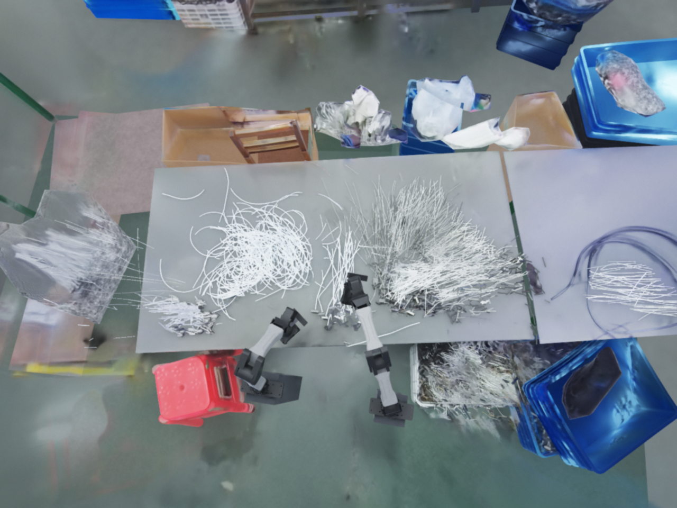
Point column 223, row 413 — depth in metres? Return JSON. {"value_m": 2.75}
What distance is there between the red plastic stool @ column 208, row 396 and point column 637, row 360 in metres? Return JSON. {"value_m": 2.08}
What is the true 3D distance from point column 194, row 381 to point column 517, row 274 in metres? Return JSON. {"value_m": 1.66}
